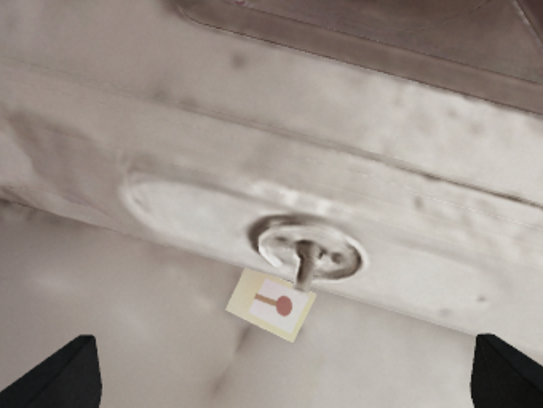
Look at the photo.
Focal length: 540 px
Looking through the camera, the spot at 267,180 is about nine inches away.
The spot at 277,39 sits nine inches from the camera.
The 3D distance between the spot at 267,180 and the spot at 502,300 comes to five inches.
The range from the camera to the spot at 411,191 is nine inches.
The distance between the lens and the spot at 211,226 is eleven inches.
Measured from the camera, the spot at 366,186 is nine inches away.
